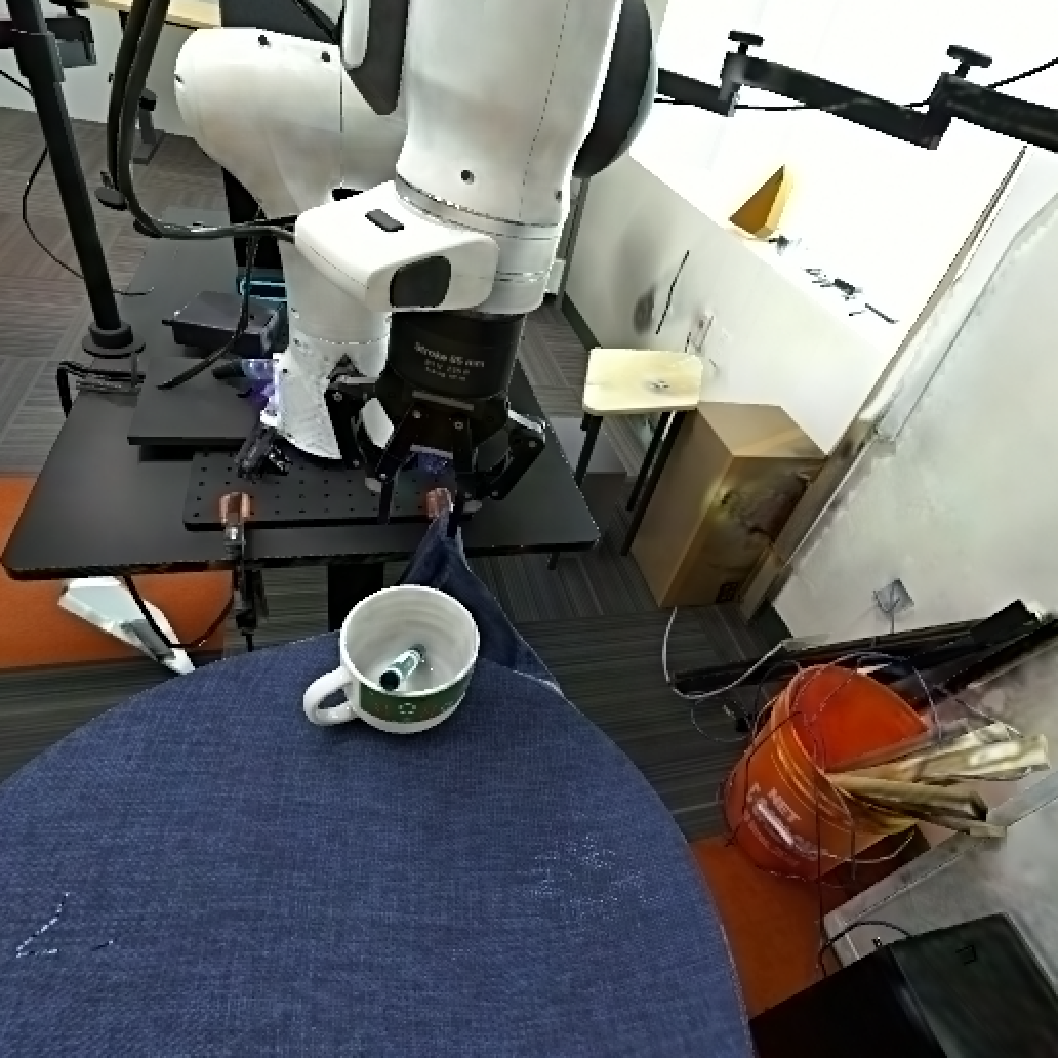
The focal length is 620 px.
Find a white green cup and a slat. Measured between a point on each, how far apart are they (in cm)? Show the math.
White green cup: at (419, 710), depth ≈ 52.2 cm
Slat: at (892, 796), depth ≈ 96.9 cm
Offset across the image ≈ 69.3 cm
Depth offset = 96.9 − 52.2 = 44.7 cm
Distance = √(offset across the image² + depth offset²) = √(69.3² + 44.7²) = 82.5 cm
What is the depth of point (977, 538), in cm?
121.2
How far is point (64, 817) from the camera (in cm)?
46.5
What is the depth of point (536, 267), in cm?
31.5
